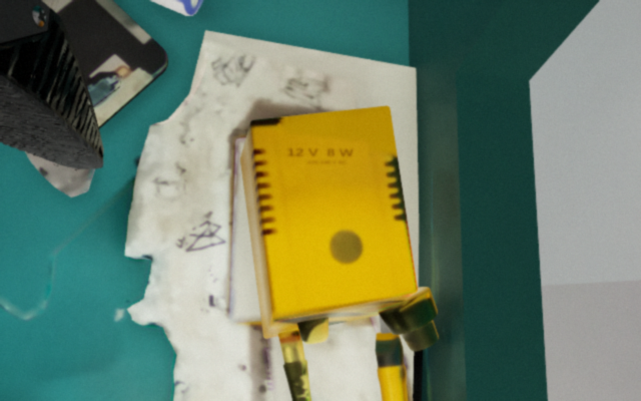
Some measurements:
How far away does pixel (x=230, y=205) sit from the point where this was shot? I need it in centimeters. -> 26.0 centimeters
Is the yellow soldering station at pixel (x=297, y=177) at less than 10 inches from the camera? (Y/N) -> Y
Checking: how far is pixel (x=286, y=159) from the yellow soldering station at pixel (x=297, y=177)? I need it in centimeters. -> 0.8 centimeters
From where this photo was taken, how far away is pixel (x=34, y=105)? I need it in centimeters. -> 13.3 centimeters
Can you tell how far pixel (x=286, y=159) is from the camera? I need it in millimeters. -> 221 millimeters
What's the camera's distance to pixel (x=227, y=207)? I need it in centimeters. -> 25.9 centimeters
